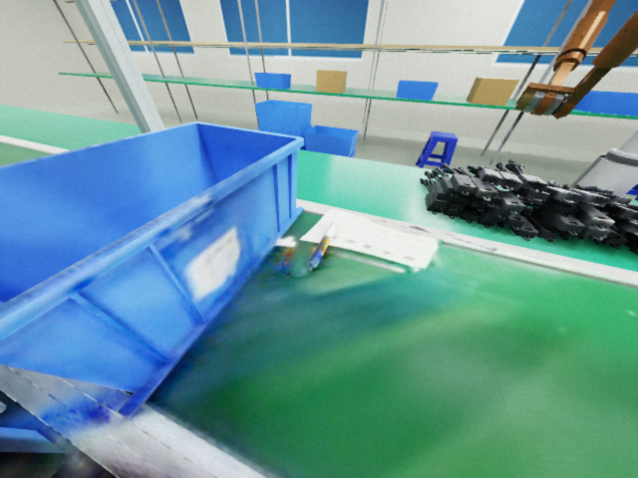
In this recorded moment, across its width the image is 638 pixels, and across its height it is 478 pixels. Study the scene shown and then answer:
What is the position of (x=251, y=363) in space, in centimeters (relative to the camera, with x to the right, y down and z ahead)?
(-8.3, 15.4, 24.0)

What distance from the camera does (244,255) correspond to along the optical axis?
322 mm

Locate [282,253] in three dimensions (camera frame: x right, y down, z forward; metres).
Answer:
(-0.072, 0.028, 0.382)

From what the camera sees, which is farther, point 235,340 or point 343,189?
point 343,189

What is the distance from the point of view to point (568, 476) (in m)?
0.181

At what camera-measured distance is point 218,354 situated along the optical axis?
247mm

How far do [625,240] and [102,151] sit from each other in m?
1.020

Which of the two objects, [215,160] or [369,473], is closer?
[369,473]

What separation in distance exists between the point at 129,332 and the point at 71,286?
7.1 cm

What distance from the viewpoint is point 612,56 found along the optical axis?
502 mm

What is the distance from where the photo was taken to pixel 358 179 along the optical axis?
0.637 meters

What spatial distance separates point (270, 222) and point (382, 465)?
0.344m

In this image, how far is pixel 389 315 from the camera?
29.3 centimetres

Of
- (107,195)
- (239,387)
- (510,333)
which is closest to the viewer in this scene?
(239,387)

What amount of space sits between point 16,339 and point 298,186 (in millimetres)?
532

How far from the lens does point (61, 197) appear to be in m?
0.285

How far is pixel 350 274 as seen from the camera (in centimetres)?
34.9
